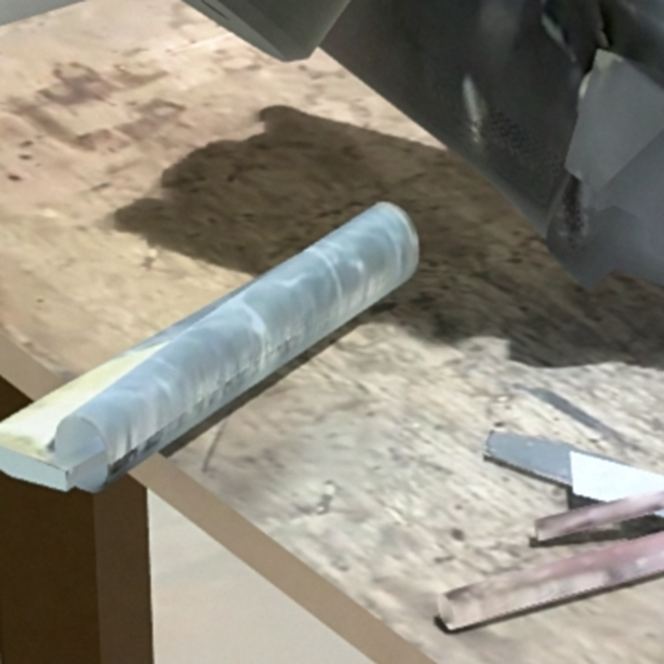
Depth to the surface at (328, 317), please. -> Somewhere near 1.23 m.
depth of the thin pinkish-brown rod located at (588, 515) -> Roughly 1.14 m.
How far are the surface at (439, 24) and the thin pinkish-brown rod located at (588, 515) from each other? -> That's roughly 0.16 m.
